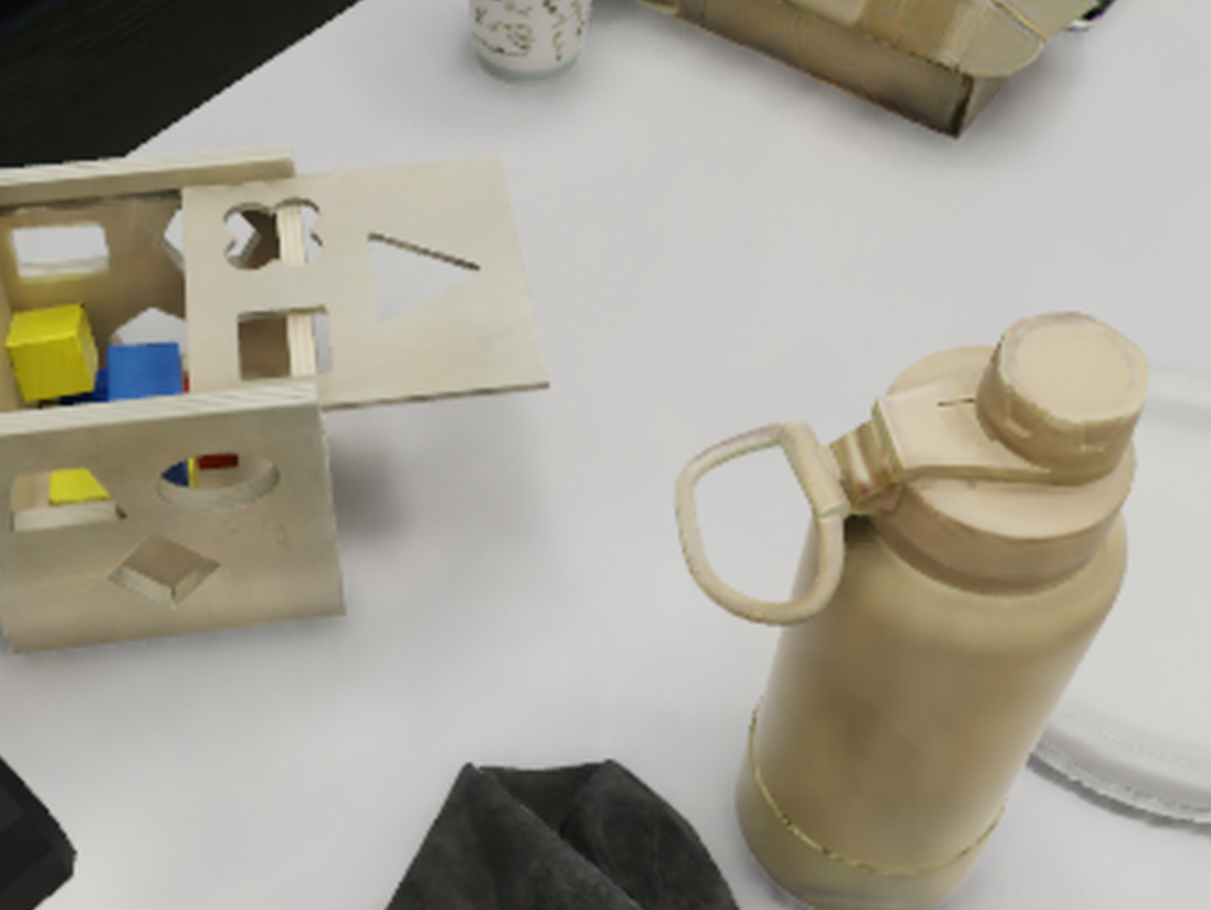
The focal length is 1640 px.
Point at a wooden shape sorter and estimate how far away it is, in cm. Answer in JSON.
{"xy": [162, 586], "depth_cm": 67.4}
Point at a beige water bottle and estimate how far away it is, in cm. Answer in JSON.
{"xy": [915, 764], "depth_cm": 51.1}
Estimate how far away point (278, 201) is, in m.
0.663
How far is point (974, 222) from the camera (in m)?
0.842
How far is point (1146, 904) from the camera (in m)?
0.614
